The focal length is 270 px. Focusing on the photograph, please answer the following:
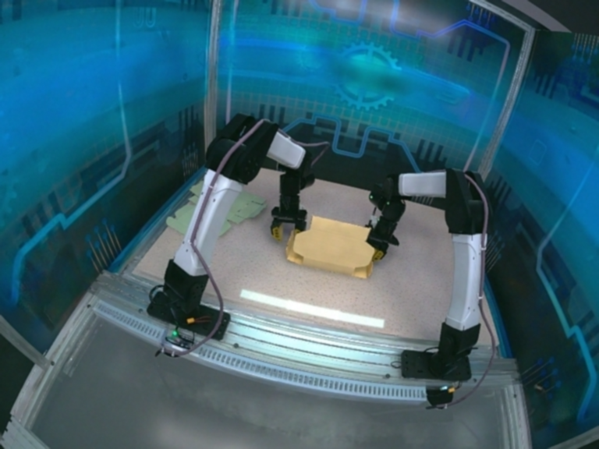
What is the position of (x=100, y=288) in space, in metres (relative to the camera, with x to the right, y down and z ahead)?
(-0.541, 0.175, 0.579)

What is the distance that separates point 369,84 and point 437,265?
70.7 centimetres

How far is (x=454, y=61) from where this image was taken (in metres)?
0.77

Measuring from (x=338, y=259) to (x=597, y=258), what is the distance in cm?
71.0

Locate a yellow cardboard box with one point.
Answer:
[341, 238]

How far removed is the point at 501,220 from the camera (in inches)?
32.21

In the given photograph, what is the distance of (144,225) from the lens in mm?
813

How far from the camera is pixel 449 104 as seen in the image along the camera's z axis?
0.87 m

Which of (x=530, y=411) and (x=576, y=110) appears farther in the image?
(x=576, y=110)

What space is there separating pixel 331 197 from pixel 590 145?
0.95m

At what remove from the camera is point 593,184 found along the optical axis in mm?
390

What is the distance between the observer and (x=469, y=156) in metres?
0.97

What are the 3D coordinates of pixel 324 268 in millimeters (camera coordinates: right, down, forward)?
(72, 125, 756)

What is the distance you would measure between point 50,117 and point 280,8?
33.05 inches

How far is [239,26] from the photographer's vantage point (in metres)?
0.83

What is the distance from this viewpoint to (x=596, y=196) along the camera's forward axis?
0.38 metres

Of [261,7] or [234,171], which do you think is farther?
[261,7]
